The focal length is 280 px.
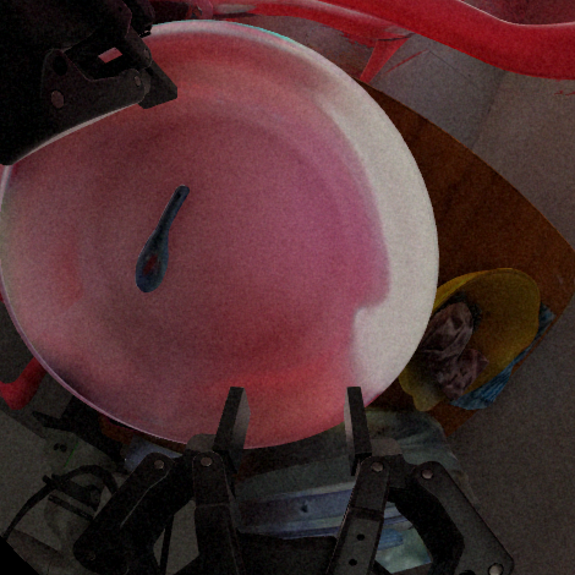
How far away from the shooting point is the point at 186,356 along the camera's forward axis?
30.4cm

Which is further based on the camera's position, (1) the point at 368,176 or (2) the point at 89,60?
(1) the point at 368,176

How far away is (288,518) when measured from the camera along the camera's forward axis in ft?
0.685

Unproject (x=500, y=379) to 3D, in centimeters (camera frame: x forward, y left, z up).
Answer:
(34.8, -33.8, -15.8)

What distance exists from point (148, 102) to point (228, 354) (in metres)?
0.262

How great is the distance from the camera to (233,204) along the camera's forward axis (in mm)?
232

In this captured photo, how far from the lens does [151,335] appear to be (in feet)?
0.965

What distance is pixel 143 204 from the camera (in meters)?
0.230

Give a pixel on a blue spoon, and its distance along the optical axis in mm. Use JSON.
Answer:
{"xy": [149, 257], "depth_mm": 246}

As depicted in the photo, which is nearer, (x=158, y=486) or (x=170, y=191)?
(x=158, y=486)

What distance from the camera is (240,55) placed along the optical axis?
0.094 metres

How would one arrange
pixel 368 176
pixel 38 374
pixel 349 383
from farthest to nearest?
pixel 38 374
pixel 349 383
pixel 368 176

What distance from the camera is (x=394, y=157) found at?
4.80 inches

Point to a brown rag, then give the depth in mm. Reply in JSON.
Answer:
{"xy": [436, 340], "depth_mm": 242}

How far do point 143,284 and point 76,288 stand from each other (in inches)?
2.86

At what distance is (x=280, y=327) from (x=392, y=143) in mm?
219

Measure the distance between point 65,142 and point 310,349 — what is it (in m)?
0.273

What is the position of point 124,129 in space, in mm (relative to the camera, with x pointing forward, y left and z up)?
(165, 127, 115)

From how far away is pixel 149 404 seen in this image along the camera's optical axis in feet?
0.817
